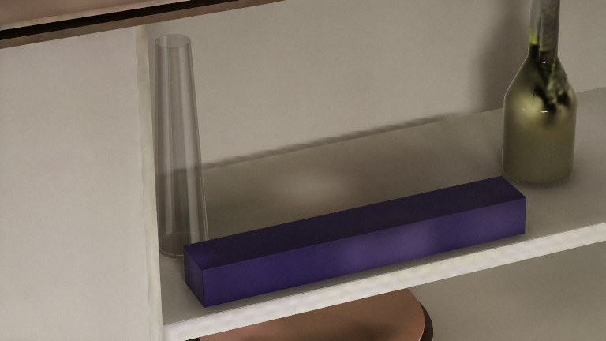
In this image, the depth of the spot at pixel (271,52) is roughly 1.78 m.
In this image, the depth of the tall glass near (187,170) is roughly 1.63 m.
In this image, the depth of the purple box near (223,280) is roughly 1.59 m.
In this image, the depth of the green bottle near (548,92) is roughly 1.74 m.
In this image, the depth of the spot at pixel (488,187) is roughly 1.69 m.
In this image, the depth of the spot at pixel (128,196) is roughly 1.46 m.
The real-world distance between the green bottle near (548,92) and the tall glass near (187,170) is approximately 0.33 m.
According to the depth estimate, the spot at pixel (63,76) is 1.40 m from the camera.
